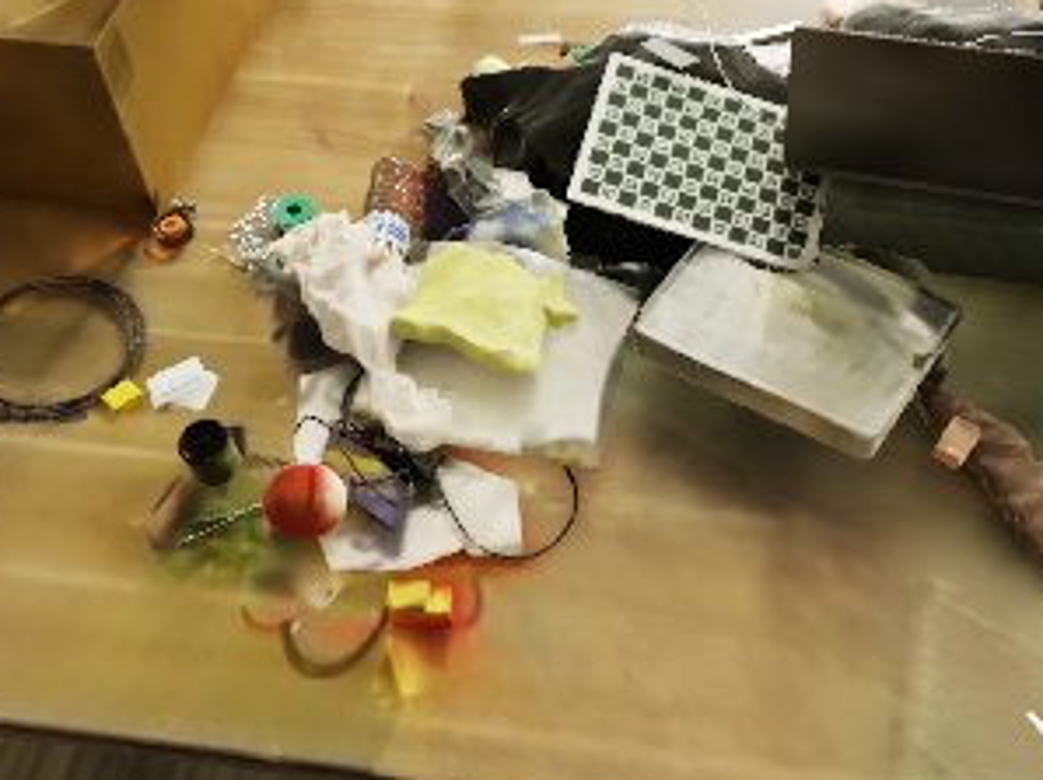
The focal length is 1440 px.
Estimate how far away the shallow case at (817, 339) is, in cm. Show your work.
Actual span ≈ 28.9 cm
Edges: (672, 272), (916, 385)
Apparent span = √((916 - 672)² + (385 - 272)²) = 269 px
Depth = focal length × actual span / apparent span = 1440 × 28.9 / 269 = 154.7 cm
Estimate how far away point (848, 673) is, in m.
1.372
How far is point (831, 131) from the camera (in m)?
1.511
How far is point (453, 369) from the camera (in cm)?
156.3
